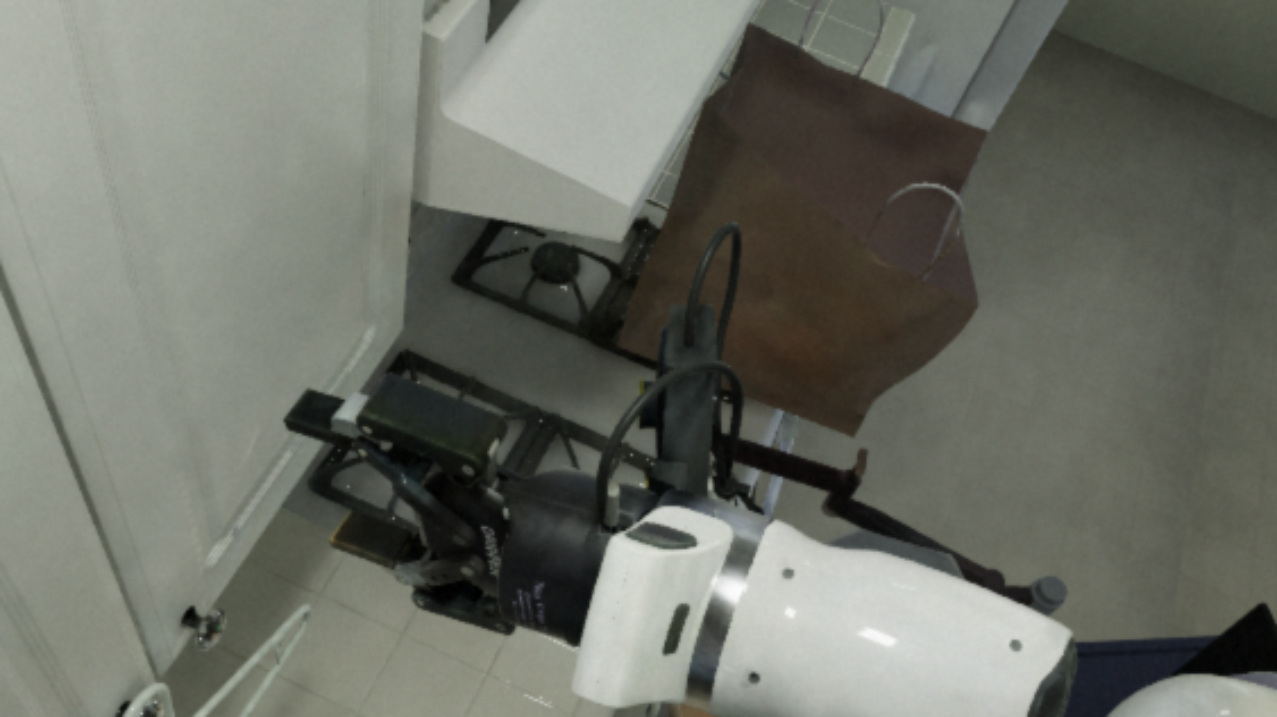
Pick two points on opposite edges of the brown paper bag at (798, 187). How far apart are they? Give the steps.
Actual span ~ 34.8 cm
Edge pixels: (689, 147), (966, 250)
Span in pixels = sqrt((966 - 689)**2 + (250 - 147)**2) = 296 px
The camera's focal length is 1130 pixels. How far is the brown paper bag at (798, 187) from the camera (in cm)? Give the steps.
Distance from the camera = focal length * actual span / span in pixels = 1130 * 34.8 / 296 = 132.9 cm
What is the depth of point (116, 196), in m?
0.497
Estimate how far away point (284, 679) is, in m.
1.304
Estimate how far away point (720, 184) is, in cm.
131.9
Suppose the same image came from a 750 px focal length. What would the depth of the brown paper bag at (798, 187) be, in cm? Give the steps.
Distance from the camera = focal length * actual span / span in pixels = 750 * 34.8 / 296 = 88.2 cm
